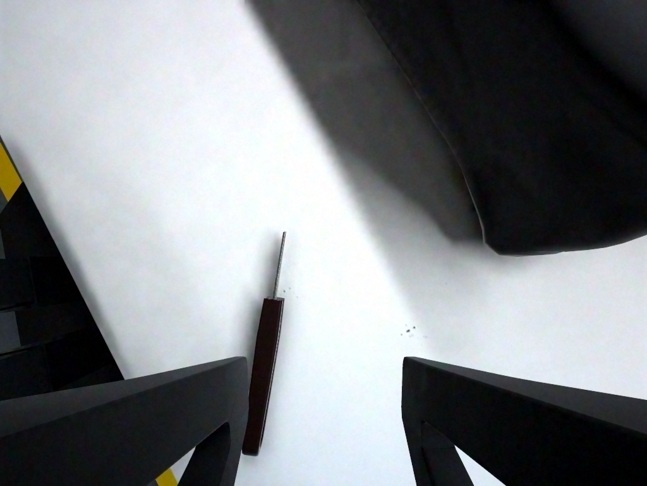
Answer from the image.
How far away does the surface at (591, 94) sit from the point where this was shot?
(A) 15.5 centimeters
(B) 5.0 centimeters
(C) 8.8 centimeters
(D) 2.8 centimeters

C

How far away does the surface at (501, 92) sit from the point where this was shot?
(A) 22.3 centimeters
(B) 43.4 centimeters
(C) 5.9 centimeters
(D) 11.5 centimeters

D

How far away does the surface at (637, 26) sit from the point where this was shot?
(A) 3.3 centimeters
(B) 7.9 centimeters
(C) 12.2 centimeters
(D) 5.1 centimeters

B

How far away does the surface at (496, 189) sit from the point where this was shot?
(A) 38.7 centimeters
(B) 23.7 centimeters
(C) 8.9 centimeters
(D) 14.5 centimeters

D

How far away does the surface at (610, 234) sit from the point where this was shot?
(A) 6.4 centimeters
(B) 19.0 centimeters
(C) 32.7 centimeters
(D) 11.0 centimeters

D

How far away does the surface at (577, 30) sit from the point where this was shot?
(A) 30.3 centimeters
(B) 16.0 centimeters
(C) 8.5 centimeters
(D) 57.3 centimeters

C

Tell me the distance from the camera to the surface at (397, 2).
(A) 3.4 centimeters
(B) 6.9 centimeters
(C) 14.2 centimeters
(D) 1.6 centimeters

C

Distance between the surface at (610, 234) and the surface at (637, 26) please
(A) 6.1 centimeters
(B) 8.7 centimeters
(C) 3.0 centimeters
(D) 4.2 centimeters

A

